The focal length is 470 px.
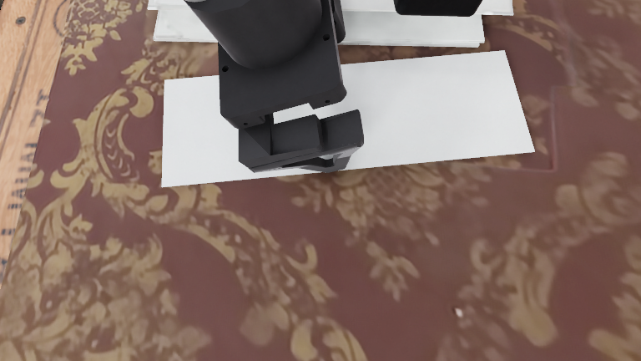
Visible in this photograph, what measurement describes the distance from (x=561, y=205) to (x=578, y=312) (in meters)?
0.07

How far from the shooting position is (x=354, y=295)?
0.30m

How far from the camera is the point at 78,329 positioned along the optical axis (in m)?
0.29

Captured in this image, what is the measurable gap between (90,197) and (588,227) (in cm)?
33.4

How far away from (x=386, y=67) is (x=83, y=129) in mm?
227

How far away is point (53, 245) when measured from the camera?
308 mm

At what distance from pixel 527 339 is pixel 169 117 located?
27.9 cm

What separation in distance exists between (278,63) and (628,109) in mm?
269

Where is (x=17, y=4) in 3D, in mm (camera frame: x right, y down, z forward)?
(-248, -144, 386)

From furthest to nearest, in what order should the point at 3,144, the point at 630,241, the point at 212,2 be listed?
the point at 3,144, the point at 630,241, the point at 212,2

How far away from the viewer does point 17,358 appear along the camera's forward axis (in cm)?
28.2

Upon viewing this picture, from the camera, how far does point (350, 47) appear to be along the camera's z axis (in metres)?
0.37

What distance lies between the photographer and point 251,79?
0.24 m

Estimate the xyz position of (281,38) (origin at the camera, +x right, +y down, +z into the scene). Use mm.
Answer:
(-19, -68, 225)

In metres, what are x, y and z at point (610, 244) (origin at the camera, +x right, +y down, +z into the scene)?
(0.189, 0.042, 0.308)

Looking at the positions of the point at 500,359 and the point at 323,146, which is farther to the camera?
the point at 500,359

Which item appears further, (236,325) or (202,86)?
(202,86)

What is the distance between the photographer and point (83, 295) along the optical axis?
0.972 feet

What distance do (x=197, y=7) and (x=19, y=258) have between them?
0.21 meters

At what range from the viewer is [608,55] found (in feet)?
1.20

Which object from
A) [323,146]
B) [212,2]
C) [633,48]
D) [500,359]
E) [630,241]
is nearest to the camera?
[212,2]

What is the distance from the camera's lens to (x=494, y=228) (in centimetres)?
31.2

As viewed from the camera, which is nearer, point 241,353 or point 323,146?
point 323,146
